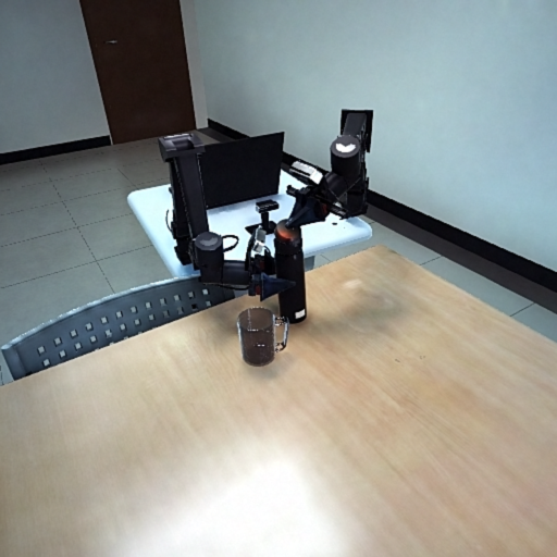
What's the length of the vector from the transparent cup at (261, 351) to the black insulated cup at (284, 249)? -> 21.8 centimeters or so.
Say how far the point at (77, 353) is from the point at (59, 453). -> About 30.6 centimeters, straight-line.
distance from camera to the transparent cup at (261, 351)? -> That's 91.6 centimeters.
